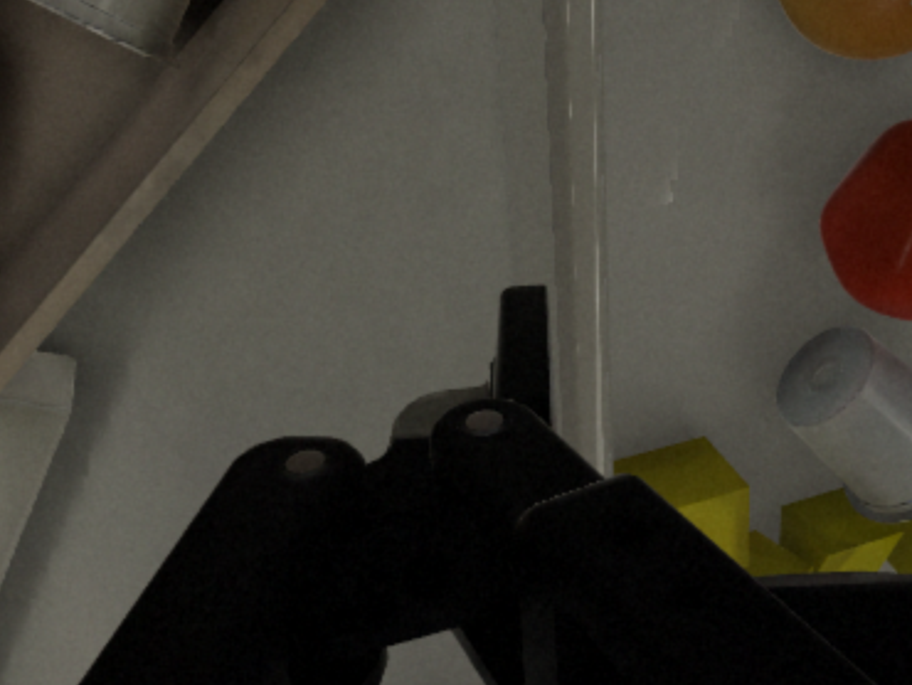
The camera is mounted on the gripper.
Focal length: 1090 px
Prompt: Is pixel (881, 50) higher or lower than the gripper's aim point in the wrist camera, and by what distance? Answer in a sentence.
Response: In the gripper's frame, pixel (881, 50)'s up/down displacement from the approach line is 1.2cm up.

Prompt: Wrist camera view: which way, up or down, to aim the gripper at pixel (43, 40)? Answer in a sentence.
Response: Going by the hand-eye camera, the hand must shift toward pixel (43, 40) up.

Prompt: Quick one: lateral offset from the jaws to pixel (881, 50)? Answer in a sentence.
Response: Compared with the fingertips, pixel (881, 50) sits off to the side by 6.0cm right.

